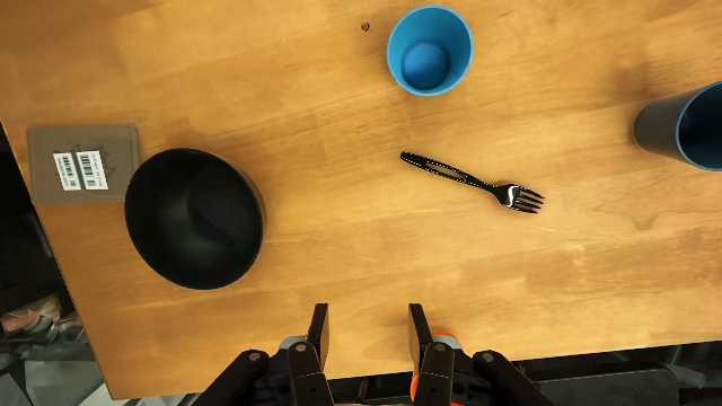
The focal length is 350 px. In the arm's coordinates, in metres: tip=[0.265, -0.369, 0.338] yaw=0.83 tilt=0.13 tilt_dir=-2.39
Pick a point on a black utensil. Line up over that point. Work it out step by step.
Black utensil: at (511, 191)
Spot straight below the gripper: (390, 211)
Offset right in the image ≈ 0.139 m
Offset up in the image ≈ 0.033 m
Image right, in the arm's axes = (cos(yaw), sin(yaw)) = (cos(0.83), sin(0.83)) = (0.675, 0.738)
Image up, in the arm's axes = (-sin(yaw), cos(yaw)) = (-0.738, 0.675)
Move = offset right × image right + offset up × image up = 0.139 × (0.675, 0.738) + 0.033 × (-0.738, 0.675) = (0.069, 0.125) m
New position = tip + move = (0.265, -0.369) + (0.069, 0.125) = (0.334, -0.244) m
Distance to move = √(0.069² + 0.125²) = 0.143 m
Lined up before moving (within 0.02 m)? 0.143 ≥ 0.02, so no
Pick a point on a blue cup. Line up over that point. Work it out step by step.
Blue cup: at (434, 49)
Spot straight below the gripper: (390, 211)
Offset right in the image ≈ 0.046 m
Offset up in the image ≈ 0.190 m
Image right, in the arm's axes = (cos(yaw), sin(yaw)) = (cos(0.83), sin(0.83)) = (0.675, 0.738)
Image up, in the arm's axes = (-sin(yaw), cos(yaw)) = (-0.738, 0.675)
Move = offset right × image right + offset up × image up = 0.046 × (0.675, 0.738) + 0.190 × (-0.738, 0.675) = (-0.109, 0.162) m
New position = tip + move = (0.265, -0.369) + (-0.109, 0.162) = (0.156, -0.207) m
Distance to move = √((-0.109)² + 0.162²) = 0.195 m
Lined up before moving (within 0.02 m)? 0.195 ≥ 0.02, so no
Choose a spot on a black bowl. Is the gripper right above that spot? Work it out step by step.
Black bowl: at (185, 224)
Spot straight below the gripper: (390, 211)
Offset right in the image ≈ -0.276 m
Offset up in the image ≈ -0.026 m
Image right, in the arm's axes = (cos(yaw), sin(yaw)) = (cos(0.83), sin(0.83)) = (0.675, 0.738)
Image up, in the arm's axes = (-sin(yaw), cos(yaw)) = (-0.738, 0.675)
Move = offset right × image right + offset up × image up = -0.276 × (0.675, 0.738) + (-0.026) × (-0.738, 0.675) = (-0.167, -0.221) m
New position = tip + move = (0.265, -0.369) + (-0.167, -0.221) = (0.098, -0.590) m
Distance to move = √((-0.167)² + (-0.221)²) = 0.277 m
Lined up (within 0.02 m)? 0.277 ≥ 0.02, so no
